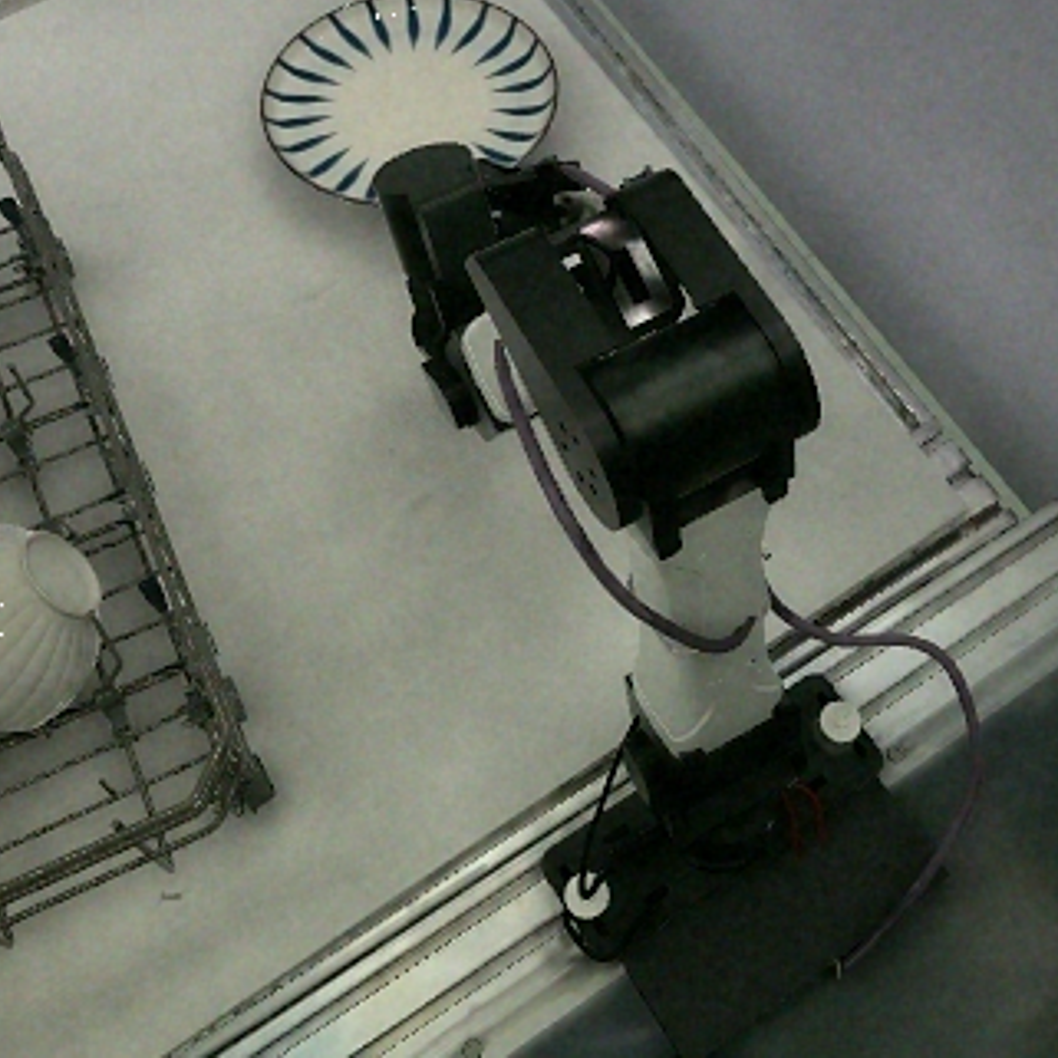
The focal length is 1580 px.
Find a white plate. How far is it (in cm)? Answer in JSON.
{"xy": [410, 41], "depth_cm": 112.6}
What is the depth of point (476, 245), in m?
0.84
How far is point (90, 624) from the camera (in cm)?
86.4
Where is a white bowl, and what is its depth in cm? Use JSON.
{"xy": [28, 657], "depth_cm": 82.6}
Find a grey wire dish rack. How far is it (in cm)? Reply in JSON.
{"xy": [44, 255], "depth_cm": 88.3}
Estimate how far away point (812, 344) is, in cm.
107.1
